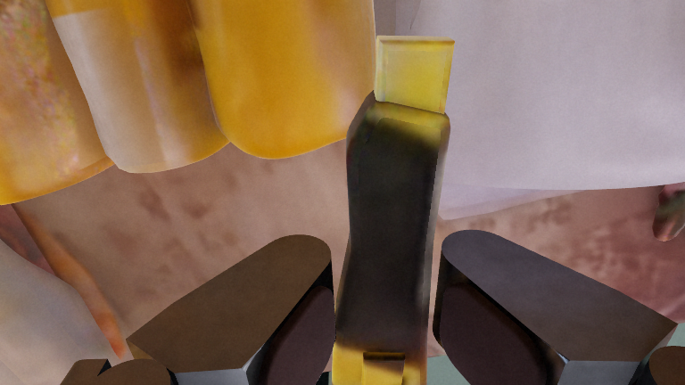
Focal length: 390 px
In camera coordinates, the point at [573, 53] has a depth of 16.0 cm.
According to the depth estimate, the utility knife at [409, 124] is 9.2 cm from the camera.
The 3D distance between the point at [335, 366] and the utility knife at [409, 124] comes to 9.1 cm.
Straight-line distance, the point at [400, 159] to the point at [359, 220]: 2.0 cm.
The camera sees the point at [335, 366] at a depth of 13.6 cm.
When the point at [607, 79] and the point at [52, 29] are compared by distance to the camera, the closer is the point at [607, 79].
